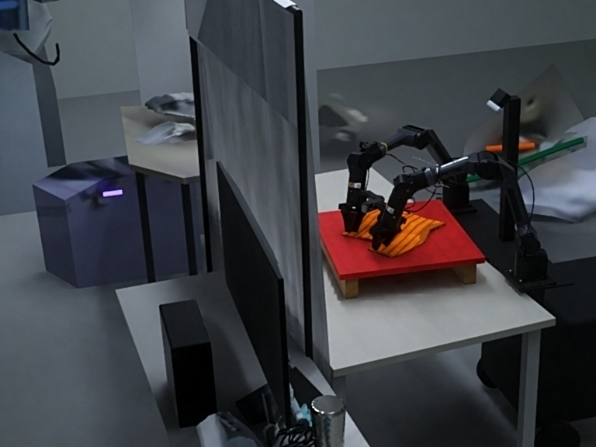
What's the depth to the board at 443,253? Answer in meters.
3.2m
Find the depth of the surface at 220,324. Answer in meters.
3.1m
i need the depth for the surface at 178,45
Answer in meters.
4.9m
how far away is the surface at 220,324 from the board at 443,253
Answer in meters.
0.7m
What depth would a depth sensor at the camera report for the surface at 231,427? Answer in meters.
2.5m
